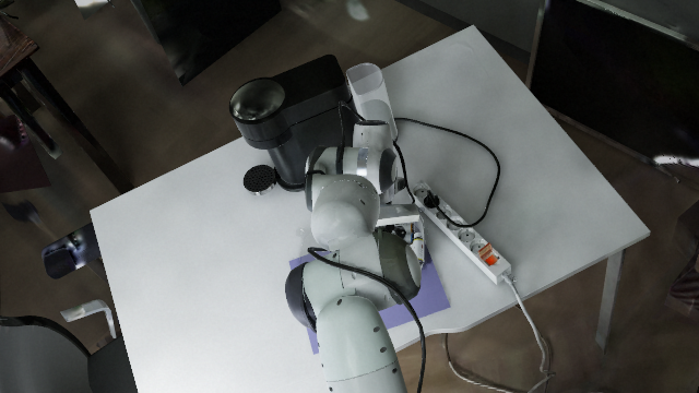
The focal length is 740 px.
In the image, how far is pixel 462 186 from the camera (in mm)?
1826

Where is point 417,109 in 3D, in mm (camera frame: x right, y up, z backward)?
(184, 234, -1989)

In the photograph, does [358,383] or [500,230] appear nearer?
[358,383]

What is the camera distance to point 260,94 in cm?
170.4

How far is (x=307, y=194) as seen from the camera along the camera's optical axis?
132.7 cm

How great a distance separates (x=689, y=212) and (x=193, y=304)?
1.536 meters

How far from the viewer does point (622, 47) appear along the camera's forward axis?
242.6 centimetres

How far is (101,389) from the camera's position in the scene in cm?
201.2

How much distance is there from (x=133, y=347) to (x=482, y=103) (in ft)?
3.532

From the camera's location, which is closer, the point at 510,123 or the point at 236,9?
the point at 510,123

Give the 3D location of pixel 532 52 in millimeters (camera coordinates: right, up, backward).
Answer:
(668, 525, -2699)

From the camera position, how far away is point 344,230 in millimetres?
1161

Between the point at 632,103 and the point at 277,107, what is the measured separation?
4.592ft

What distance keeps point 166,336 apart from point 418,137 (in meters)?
0.809

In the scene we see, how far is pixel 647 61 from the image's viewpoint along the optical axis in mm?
2386

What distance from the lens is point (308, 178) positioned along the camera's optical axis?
1.362m

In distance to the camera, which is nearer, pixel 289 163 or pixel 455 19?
pixel 289 163
